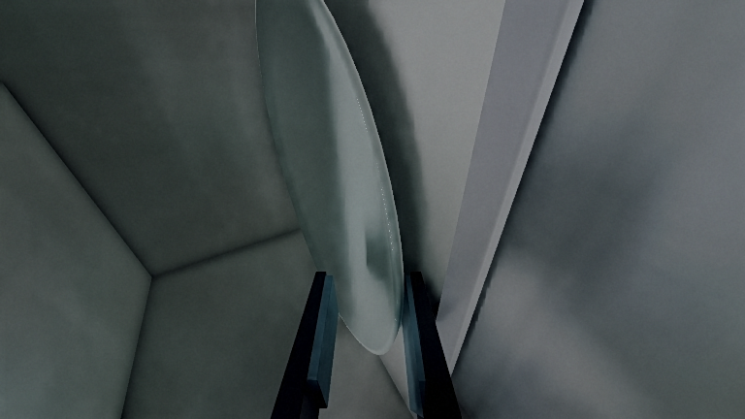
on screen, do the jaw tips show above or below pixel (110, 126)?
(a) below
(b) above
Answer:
(a)
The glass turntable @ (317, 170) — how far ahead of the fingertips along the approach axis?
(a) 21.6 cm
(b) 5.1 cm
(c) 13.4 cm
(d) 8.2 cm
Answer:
(d)
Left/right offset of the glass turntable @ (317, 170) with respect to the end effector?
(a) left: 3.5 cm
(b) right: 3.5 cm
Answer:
(a)
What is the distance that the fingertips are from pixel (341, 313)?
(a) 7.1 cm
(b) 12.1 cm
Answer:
(b)
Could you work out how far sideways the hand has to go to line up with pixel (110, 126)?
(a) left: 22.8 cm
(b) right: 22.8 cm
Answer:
(a)
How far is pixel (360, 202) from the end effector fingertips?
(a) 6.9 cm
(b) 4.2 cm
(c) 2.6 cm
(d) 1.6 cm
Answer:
(b)
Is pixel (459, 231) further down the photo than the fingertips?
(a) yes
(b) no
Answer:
(b)
